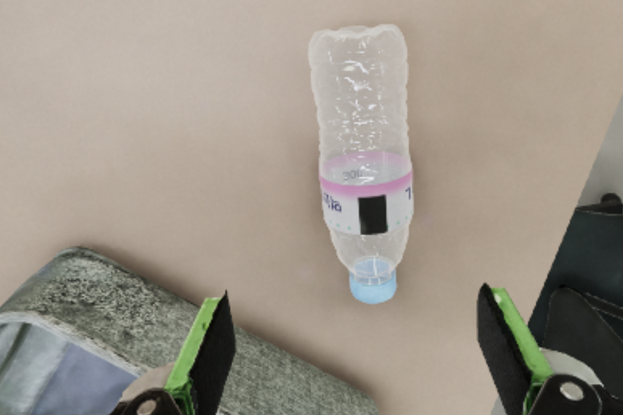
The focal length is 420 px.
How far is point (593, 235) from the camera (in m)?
0.770
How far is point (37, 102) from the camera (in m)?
0.267
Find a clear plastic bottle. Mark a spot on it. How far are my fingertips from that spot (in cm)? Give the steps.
Where the fingertips would meet: at (353, 295), depth ≈ 15.7 cm
Clear plastic bottle: at (366, 192), depth ≈ 22.5 cm
Forward = object depth - fingertip depth = 22.5 - 15.7 = 6.8 cm
Right of the fingertips ≈ 0.9 cm
Down from the fingertips ≈ -3.2 cm
Total distance = sqrt(forward^2 + right^2 + down^2) = sqrt(6.8^2 + 0.9^2 + (-3.2)^2) = 7.6 cm
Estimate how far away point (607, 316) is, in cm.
82.2
